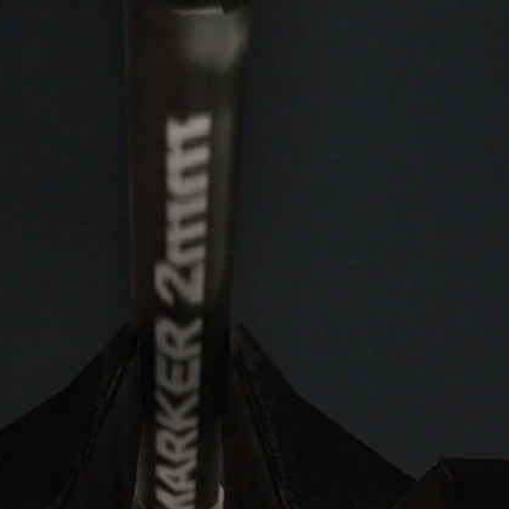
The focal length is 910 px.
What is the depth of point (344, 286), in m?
0.173
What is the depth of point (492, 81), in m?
0.143
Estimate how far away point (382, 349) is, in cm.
18.4
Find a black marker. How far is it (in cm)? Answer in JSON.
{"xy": [183, 364], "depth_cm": 13.5}
